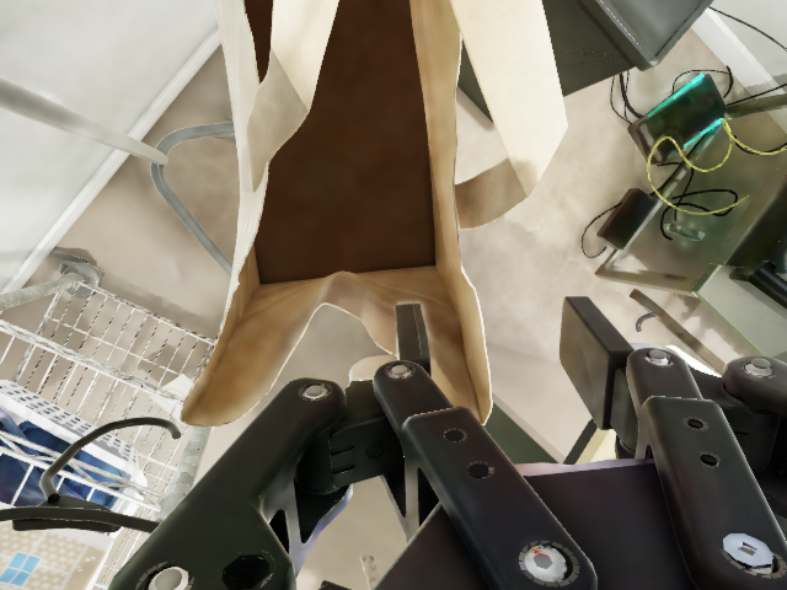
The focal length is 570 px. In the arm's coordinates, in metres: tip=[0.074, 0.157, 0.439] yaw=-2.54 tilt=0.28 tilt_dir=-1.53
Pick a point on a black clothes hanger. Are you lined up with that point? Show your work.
Black clothes hanger: at (64, 507)
Spot straight below the gripper: (348, 245)
Gap right in the image ~ -0.168 m
Gap up in the image ~ -0.093 m
Image right, in the arm's axes = (cos(yaw), sin(yaw)) = (cos(-2.54), sin(-2.54)) = (-0.824, -0.566)
Image up, in the arm's axes = (-sin(yaw), cos(yaw)) = (0.566, -0.824)
Move = gap right * image right + gap up * image up = -0.168 * (-0.824, -0.566) + (-0.093) * (0.566, -0.824) = (0.086, 0.172) m
Target = tip + move = (0.074, 0.157) + (0.086, 0.172) = (0.160, 0.329) m
Distance to move = sqrt(0.086**2 + 0.172**2) = 0.192 m
Lined up (within 0.02 m)? 0.192 >= 0.02, so no
